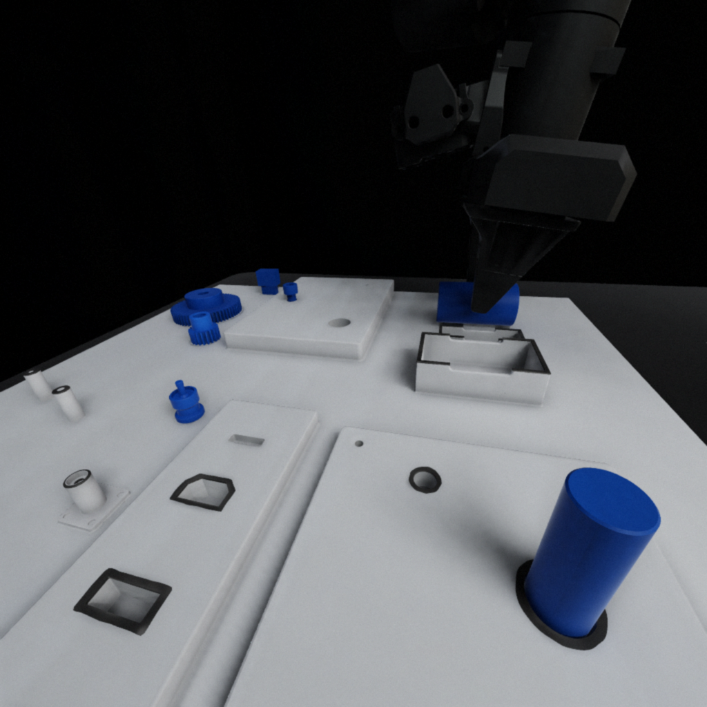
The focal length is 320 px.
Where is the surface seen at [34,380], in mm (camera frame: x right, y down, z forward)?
(-185, 15, 188)

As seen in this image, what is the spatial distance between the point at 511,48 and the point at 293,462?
0.234 m

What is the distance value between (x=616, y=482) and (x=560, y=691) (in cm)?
4.8

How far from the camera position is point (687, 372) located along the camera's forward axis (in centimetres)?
20.3

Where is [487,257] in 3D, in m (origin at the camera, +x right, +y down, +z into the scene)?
(0.084, -0.061, 0.203)

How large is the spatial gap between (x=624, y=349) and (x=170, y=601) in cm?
29.3

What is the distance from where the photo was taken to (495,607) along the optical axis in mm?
86

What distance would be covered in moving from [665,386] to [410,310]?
0.589 ft

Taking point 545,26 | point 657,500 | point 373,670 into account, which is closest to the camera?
point 373,670

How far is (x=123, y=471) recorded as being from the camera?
143mm

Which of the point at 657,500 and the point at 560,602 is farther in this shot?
the point at 657,500

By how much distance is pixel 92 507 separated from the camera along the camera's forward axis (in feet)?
0.405

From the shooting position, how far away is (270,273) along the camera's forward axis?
34.1cm

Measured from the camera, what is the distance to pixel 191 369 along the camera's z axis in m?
0.220

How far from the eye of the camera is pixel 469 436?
0.502ft

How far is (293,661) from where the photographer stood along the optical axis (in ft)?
0.257

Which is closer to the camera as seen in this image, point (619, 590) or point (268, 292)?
point (619, 590)
